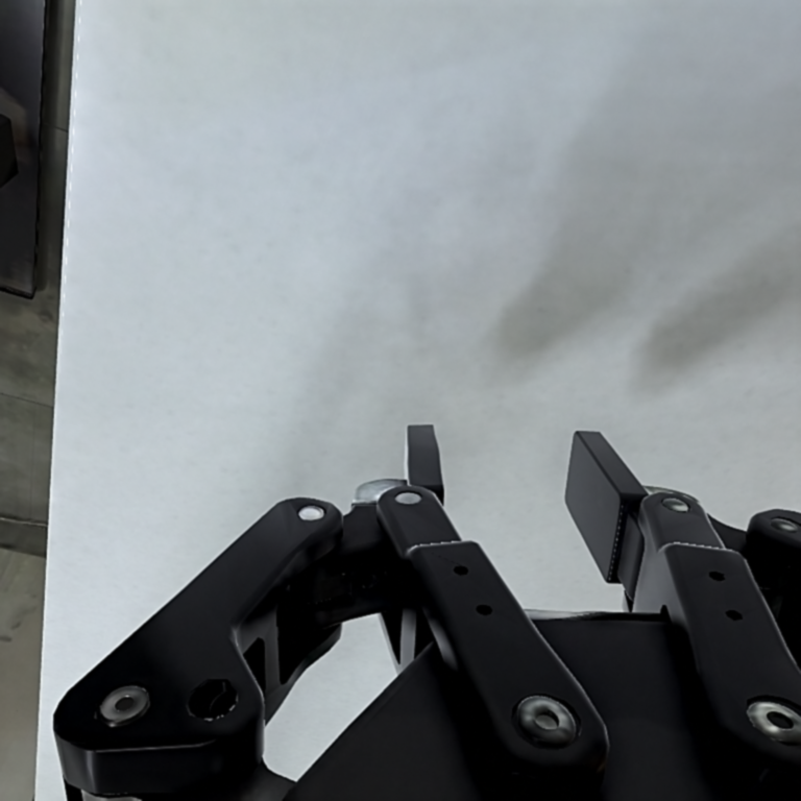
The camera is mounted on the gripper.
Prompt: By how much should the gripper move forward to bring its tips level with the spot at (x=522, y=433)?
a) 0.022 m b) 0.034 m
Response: b) 0.034 m

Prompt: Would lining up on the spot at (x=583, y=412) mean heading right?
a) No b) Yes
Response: b) Yes

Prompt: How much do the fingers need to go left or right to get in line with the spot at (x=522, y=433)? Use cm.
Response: 1.4 cm to the right

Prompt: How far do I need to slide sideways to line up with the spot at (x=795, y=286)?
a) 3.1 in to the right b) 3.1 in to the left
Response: a) 3.1 in to the right

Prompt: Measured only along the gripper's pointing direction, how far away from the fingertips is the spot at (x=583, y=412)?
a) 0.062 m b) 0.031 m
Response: b) 0.031 m

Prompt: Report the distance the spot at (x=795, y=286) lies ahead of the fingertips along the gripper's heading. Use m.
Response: 0.014 m

